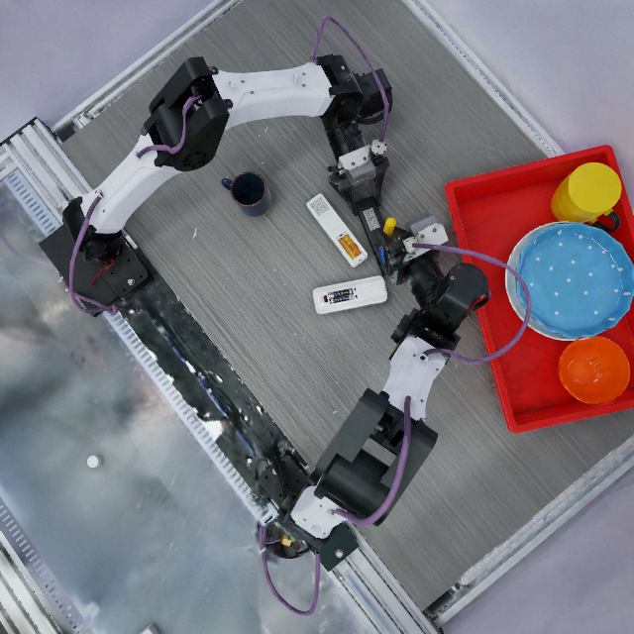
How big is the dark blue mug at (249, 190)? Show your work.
Actual span ≈ 8.4 cm
Opposite edges: (238, 175), (265, 213)
Apparent span = √((265 - 238)² + (213 - 175)²) = 47 px
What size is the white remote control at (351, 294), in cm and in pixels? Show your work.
Actual span ≈ 13.1 cm
Opposite edges: (314, 302), (385, 288)
Apparent span = √((385 - 314)² + (302 - 288)²) = 72 px
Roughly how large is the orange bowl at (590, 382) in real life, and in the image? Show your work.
Actual span ≈ 11.2 cm
Opposite edges: (570, 394), (619, 345)
Apparent span = √((619 - 570)² + (394 - 345)²) = 69 px
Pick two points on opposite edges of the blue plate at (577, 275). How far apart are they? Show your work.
Actual span ≈ 19.7 cm
Opposite edges: (560, 223), (596, 334)
Apparent span = √((596 - 560)² + (334 - 223)²) = 117 px
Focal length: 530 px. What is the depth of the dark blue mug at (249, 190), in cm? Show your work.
Distance = focal length · actual span / apparent span = 530 · 8.4 / 47 = 94.7 cm
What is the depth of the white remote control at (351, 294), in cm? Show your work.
Distance = focal length · actual span / apparent span = 530 · 13.1 / 72 = 96.4 cm
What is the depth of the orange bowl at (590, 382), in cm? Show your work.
Distance = focal length · actual span / apparent span = 530 · 11.2 / 69 = 86.0 cm
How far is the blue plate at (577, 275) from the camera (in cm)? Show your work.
Distance = focal length · actual span / apparent span = 530 · 19.7 / 117 = 89.2 cm
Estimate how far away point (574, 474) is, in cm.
91.7
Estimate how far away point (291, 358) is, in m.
0.97
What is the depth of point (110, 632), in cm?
92.9
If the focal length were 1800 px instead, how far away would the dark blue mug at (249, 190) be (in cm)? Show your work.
Distance = focal length · actual span / apparent span = 1800 · 8.4 / 47 = 321.7 cm
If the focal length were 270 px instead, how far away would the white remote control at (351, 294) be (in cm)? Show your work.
Distance = focal length · actual span / apparent span = 270 · 13.1 / 72 = 49.1 cm
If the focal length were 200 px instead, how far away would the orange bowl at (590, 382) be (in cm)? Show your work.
Distance = focal length · actual span / apparent span = 200 · 11.2 / 69 = 32.5 cm
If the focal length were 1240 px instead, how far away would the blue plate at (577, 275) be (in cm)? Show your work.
Distance = focal length · actual span / apparent span = 1240 · 19.7 / 117 = 208.8 cm
